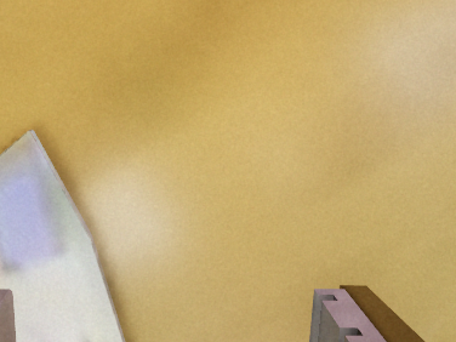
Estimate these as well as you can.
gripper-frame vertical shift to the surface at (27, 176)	up: 1.4 cm
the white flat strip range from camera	11.4 cm
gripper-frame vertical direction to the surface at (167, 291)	down
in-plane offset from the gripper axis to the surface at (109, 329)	left: 1.1 cm, then down: 1.7 cm
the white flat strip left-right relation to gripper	left
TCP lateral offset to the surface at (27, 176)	left: 2.5 cm
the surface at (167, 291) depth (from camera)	12.1 cm
